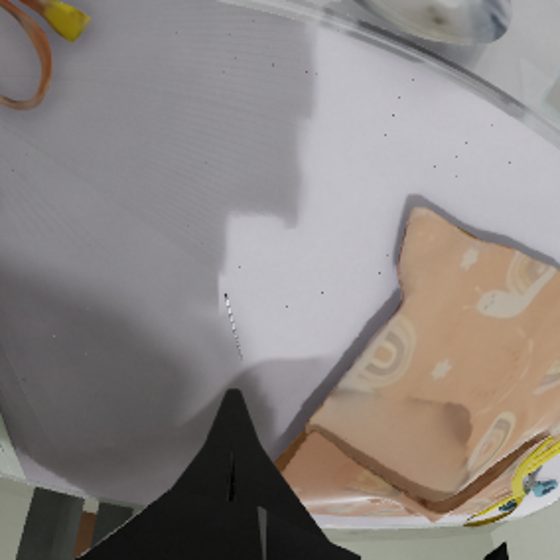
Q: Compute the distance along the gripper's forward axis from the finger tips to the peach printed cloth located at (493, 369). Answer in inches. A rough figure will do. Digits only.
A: 1
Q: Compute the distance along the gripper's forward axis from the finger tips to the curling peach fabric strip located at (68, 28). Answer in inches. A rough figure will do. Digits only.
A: 1
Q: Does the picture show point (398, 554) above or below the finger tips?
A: below
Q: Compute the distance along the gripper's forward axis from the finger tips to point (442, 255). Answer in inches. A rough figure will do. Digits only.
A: 1
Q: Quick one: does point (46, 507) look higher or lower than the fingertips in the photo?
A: lower
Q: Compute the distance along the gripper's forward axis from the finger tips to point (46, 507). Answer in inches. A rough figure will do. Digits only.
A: 3
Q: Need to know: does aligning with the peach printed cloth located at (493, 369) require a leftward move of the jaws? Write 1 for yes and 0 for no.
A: 0
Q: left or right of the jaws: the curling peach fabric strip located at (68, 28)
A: left
